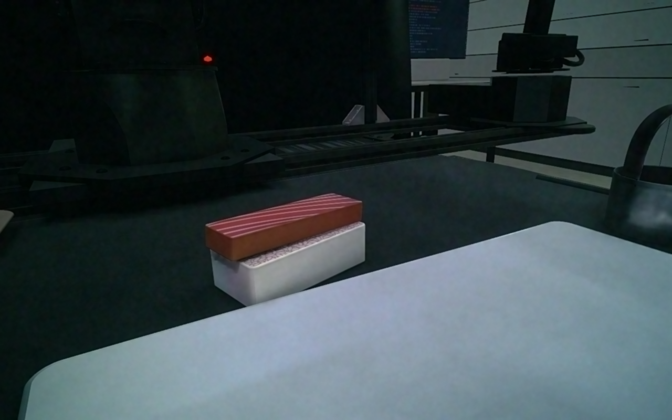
Q1. If you measured straight from the surface at x=180, y=87 to the toy salmon sushi @ x=265, y=234 with a ruler, what would you get, in m?
A1. The distance is about 0.208 m.

Q2. Quick one: how much further out is the surface at x=570, y=207 than the metal cylinder @ x=651, y=213, in m?
A2. Around 0.068 m, I think.

Q3. Looking at this photo, what's the depth of the toy salmon sushi @ x=265, y=234, in m?
A3. Estimated at 0.180 m.

Q4. which one is more distant the surface at x=45, y=140 or the surface at x=2, y=251
A4. The surface at x=45, y=140, it's more distant.

Q5. Using depth, how far is the metal cylinder @ x=651, y=213 from the surface at x=570, y=207, in m?
A5. It's about 0.068 m.

Q6. I wonder if the surface at x=237, y=308 is further away from the camera than the surface at x=101, y=4.
A6. No.

